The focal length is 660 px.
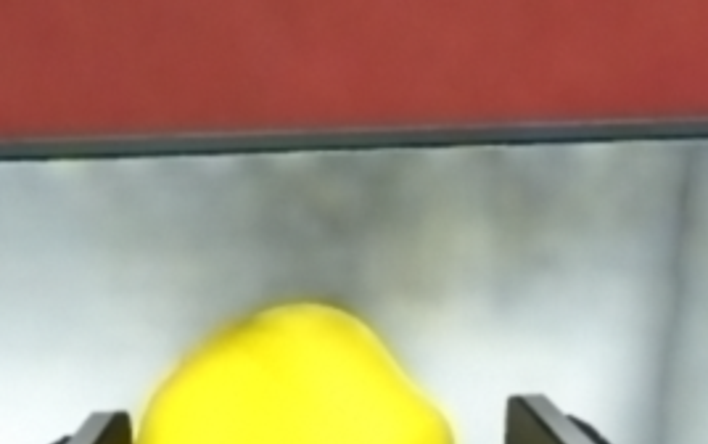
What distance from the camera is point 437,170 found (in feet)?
0.55

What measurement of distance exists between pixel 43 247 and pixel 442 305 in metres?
0.10

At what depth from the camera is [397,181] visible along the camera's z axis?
0.17 m

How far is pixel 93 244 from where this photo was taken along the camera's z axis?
0.16m

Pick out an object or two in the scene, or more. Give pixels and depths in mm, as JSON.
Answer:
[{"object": "yellow rounded block", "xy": [305, 389], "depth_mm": 116}]

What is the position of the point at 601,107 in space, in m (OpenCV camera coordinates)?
(0.061, -0.027, 0.172)

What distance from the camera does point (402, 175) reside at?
16.6 centimetres

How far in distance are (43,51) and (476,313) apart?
0.12m

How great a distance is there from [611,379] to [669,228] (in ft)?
0.14

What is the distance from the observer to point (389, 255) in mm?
167

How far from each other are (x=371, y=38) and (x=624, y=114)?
66 mm

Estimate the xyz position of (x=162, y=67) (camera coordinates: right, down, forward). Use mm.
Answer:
(-46, -35, 162)

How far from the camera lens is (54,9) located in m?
0.16

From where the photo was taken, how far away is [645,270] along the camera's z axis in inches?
6.82

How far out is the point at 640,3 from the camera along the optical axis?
17.1 centimetres
